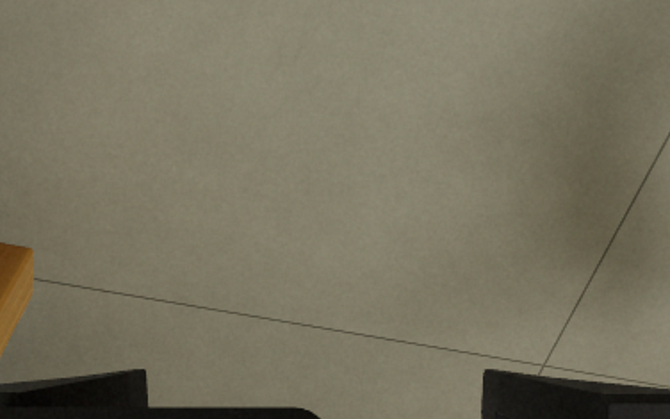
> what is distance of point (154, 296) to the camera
Close to 666 mm.
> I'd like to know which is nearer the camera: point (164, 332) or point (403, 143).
I'd say point (403, 143).
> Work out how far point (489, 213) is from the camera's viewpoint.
The depth is 623 mm.
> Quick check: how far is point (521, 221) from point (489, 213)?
My estimate is 30 mm.
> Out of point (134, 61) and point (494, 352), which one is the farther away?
The farther one is point (494, 352).
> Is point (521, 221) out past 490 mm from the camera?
Yep
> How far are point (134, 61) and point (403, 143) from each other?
That's roughly 216 mm.
